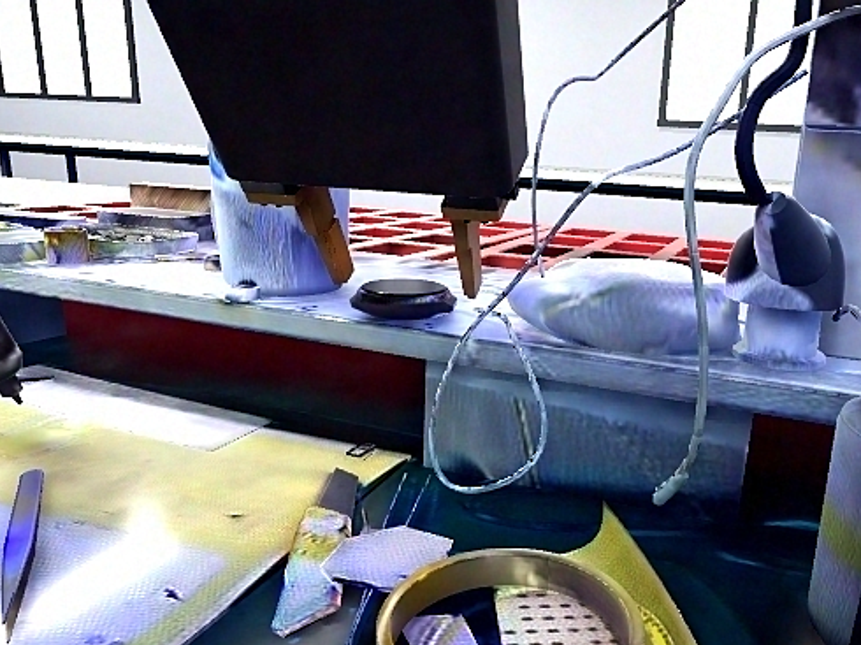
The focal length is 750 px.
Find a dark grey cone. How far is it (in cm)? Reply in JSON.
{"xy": [772, 259], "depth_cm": 29.9}
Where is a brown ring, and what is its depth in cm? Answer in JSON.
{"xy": [501, 559], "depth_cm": 28.8}
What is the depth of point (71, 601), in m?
0.27
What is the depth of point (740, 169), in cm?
27.4
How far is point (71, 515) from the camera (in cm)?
32.8
